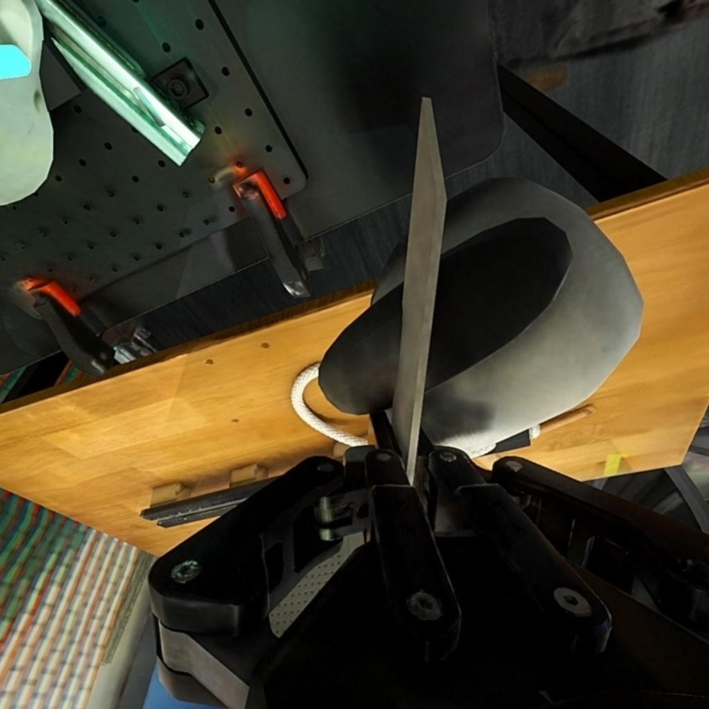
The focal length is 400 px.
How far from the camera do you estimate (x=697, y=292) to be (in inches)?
18.56

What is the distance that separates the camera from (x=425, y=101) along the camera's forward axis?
11.6 cm

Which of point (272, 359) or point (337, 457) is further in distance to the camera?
point (337, 457)

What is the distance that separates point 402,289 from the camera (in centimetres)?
14.1

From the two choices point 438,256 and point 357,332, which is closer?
point 438,256

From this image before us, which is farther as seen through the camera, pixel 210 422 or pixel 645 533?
pixel 210 422

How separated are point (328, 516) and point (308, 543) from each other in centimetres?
1.0

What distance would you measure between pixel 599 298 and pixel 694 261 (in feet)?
1.334

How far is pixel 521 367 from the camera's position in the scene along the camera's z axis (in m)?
0.151

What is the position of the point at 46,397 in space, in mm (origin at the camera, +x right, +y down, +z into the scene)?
(-442, 61, 548)

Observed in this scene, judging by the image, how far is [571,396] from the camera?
0.153 metres

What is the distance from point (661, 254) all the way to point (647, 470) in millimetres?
1117

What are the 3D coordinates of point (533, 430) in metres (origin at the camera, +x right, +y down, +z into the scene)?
(0.243, 0.104, 0.555)

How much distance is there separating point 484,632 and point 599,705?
0.124ft

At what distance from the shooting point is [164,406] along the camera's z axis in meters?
0.569

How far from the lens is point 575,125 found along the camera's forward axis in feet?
2.053

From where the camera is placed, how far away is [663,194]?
38.9cm
